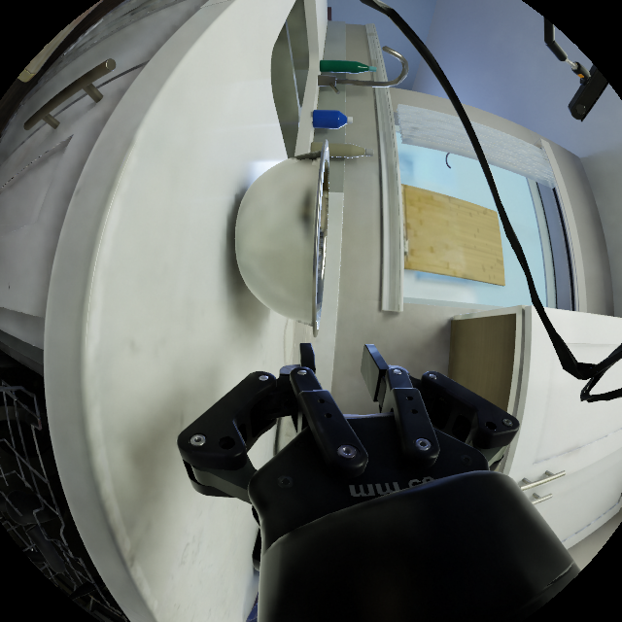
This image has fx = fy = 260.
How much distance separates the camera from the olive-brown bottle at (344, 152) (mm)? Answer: 696 mm.
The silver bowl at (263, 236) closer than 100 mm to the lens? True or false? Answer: False.
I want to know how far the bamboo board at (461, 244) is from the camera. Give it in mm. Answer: 751 mm.
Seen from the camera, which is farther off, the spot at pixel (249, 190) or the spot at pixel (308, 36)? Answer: The spot at pixel (308, 36).
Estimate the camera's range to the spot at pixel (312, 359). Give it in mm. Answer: 142 mm.
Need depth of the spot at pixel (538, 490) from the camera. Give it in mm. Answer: 317 mm.
